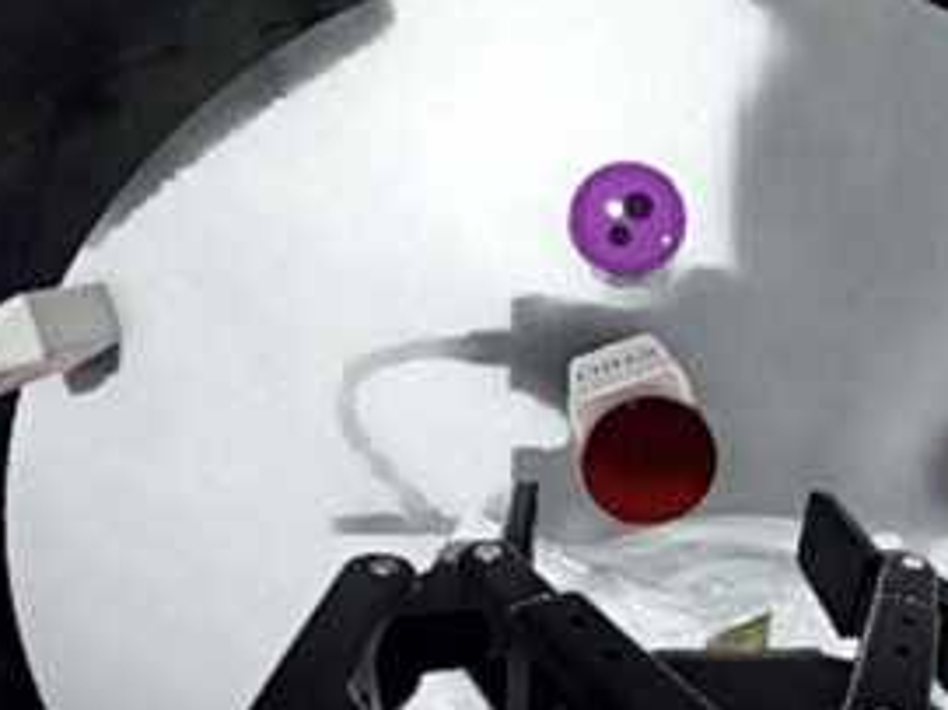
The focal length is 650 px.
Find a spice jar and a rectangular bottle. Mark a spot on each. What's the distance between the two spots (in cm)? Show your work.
Spice jar: pixel (659, 372), depth ~ 21.4 cm
Rectangular bottle: pixel (82, 327), depth ~ 26.9 cm
Difference in the image plane ~ 27.4 cm
Depth difference = 26.9 - 21.4 = 5.5 cm
Total distance = sqrt(difference in the image plane**2 + depth difference**2) = sqrt(27.4**2 + 5.5**2) = 27.9 cm
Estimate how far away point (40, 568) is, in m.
0.36
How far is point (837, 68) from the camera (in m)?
0.25
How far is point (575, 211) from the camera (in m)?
0.22
